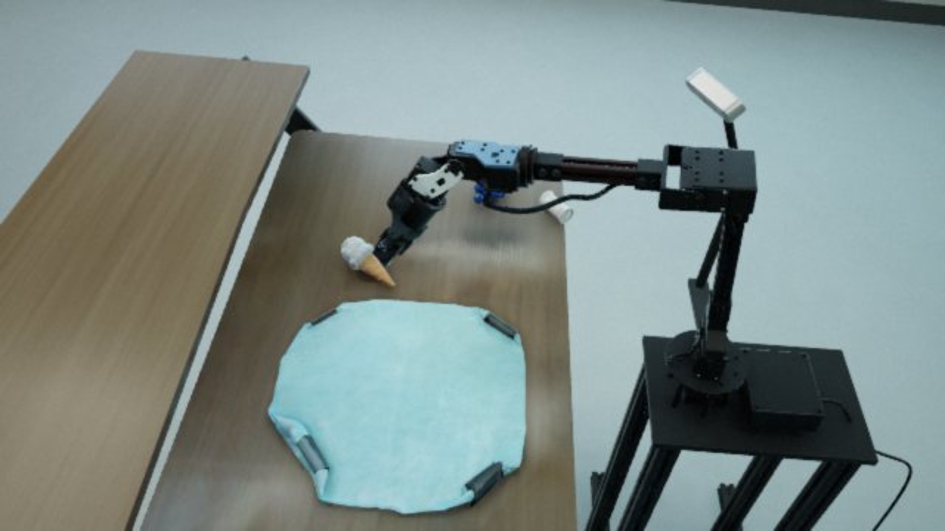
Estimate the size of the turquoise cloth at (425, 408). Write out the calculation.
Physical span ~ 30.9 cm
Opposite edges: (273, 398), (525, 415)
Span in the image = sqrt((525 - 273)**2 + (415 - 398)**2) = 253 px
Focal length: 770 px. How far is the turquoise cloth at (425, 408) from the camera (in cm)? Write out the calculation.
Distance = focal length * physical span / span in the image = 770 * 30.9 / 253 = 94.0 cm
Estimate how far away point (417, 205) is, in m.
0.882
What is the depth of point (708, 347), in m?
0.924
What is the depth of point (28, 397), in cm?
77.1
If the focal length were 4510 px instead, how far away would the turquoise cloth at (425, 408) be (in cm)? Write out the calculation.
Distance = focal length * physical span / span in the image = 4510 * 30.9 / 253 = 550.8 cm
